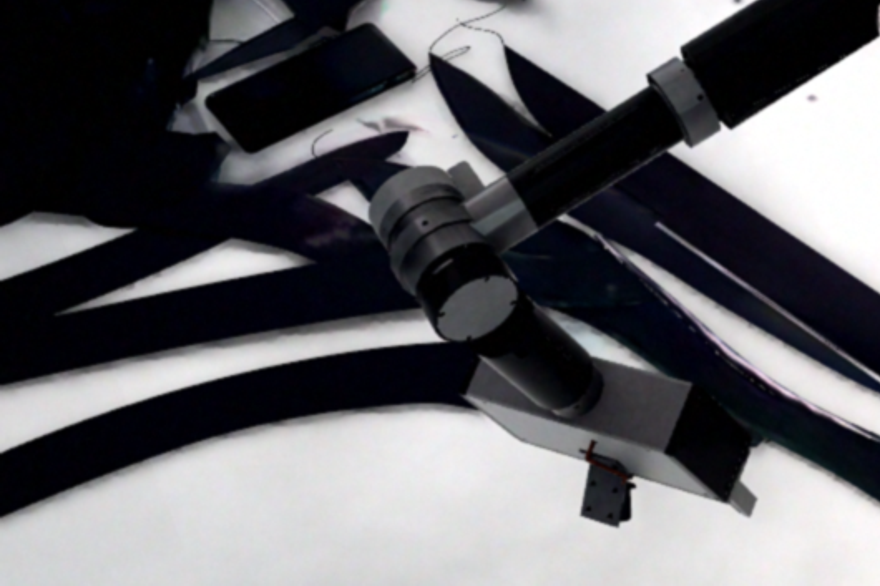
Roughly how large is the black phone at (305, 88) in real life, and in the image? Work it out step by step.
Real size ≈ 16.9 cm
Opposite edges: (224, 127), (396, 46)
Size in pixels = sqrt((396 - 224)^2 + (127 - 46)^2) = 190 px
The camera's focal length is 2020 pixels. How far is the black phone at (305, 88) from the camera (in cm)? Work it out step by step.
Depth = focal length * real size / size in pixels = 2020 * 16.9 / 190 = 179.7 cm
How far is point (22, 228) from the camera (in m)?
1.639
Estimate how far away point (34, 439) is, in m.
1.485
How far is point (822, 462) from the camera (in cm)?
143.5
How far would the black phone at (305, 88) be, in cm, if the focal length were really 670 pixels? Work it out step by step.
Depth = focal length * real size / size in pixels = 670 * 16.9 / 190 = 59.6 cm
